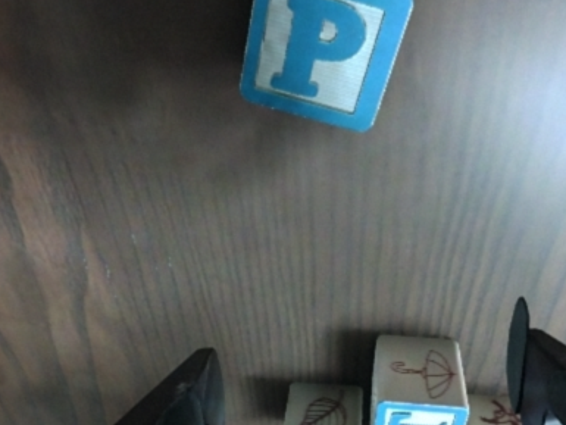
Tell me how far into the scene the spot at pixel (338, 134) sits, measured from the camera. 15.0 cm
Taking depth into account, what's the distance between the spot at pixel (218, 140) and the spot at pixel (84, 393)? 14.7 cm
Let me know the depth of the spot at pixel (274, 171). 16.0 cm
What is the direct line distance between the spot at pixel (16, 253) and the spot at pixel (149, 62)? 9.3 cm
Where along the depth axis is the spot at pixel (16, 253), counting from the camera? 19.4 cm
